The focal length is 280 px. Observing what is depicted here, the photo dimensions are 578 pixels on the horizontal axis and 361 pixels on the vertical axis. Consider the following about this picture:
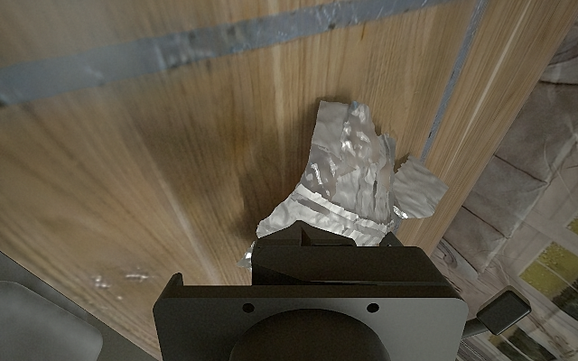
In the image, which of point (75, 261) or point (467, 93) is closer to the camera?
point (75, 261)

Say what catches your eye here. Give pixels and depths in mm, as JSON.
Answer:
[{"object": "crumpled sheet", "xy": [336, 170], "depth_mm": 235}]

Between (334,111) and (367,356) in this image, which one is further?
(334,111)

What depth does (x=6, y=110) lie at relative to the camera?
14.7 centimetres

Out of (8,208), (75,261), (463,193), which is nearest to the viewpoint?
(8,208)

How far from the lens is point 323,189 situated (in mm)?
226

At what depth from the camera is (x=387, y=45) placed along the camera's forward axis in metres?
0.26

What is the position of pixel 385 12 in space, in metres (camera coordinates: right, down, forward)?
(0.080, -0.141, 0.235)

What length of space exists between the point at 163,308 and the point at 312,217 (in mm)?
148

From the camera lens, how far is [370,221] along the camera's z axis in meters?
0.25

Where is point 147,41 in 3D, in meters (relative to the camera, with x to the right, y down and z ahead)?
(-0.081, -0.079, 0.161)

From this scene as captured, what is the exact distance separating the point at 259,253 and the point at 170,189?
149mm

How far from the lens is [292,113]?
0.25 metres

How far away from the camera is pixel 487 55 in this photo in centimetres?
35.9

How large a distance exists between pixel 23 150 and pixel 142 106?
0.07 m

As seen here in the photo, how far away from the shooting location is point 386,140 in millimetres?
293

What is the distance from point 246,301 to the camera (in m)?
0.09
